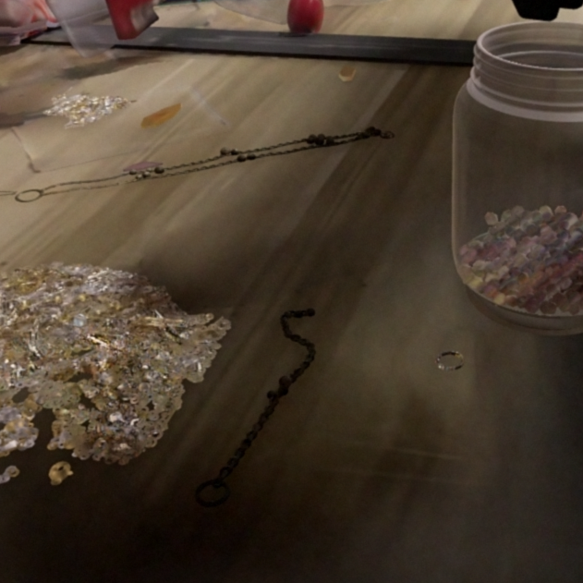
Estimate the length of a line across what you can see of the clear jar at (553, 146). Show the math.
True size ≈ 13.0 cm
Edges: (551, 335), (555, 21)
Size in pixels = √((555 − 551)² + (335 − 21)²) = 314 px
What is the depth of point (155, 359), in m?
0.399
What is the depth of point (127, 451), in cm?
35.2
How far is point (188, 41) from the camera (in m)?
0.763
